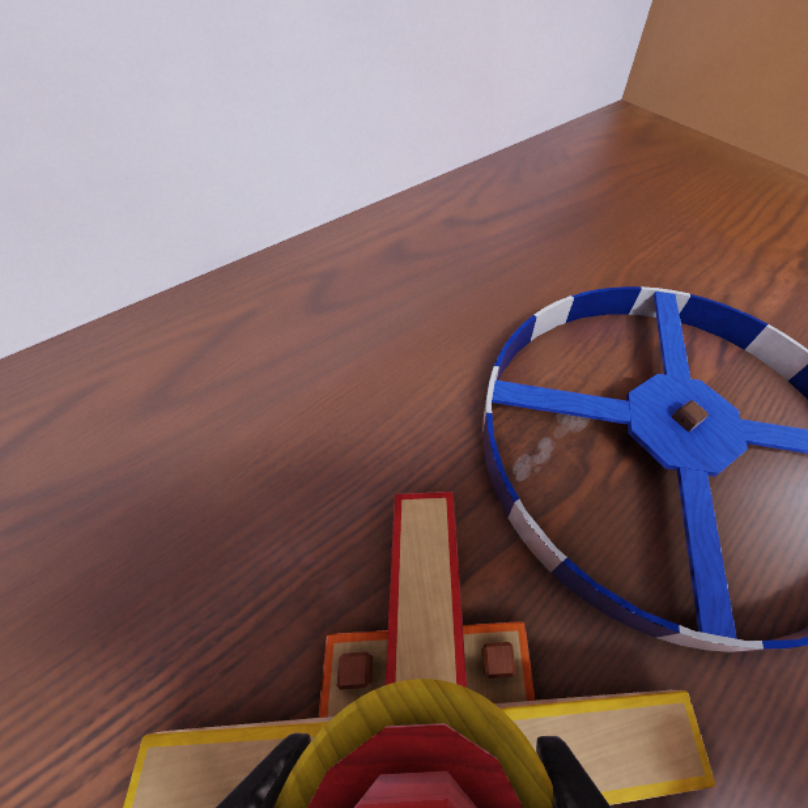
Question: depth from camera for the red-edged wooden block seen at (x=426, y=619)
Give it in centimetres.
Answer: 17.1

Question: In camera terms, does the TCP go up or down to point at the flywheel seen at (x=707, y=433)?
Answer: up

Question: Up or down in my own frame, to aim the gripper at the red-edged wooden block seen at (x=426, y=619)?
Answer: down

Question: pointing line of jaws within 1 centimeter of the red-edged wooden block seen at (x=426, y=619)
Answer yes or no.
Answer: No

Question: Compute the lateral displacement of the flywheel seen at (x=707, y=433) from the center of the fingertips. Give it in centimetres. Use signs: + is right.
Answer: 16.1

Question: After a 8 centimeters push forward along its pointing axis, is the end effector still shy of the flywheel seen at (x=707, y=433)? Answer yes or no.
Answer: Yes

